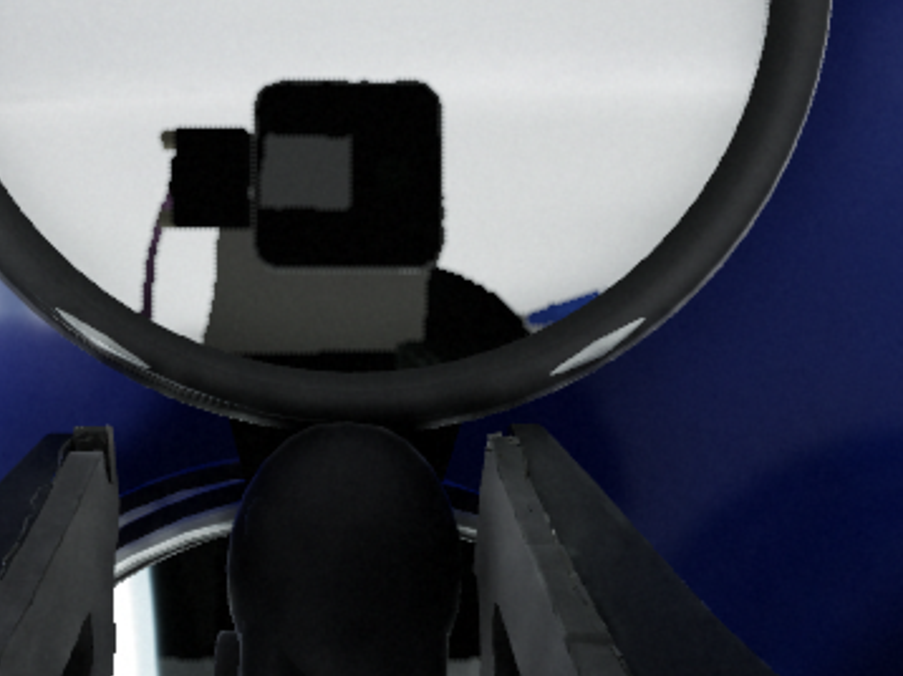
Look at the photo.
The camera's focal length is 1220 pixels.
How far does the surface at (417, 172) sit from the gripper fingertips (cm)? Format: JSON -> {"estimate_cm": 2.8}
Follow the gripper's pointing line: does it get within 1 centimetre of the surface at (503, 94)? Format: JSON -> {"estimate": false}
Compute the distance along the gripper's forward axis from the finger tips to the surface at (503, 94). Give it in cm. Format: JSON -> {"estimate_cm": 1.9}
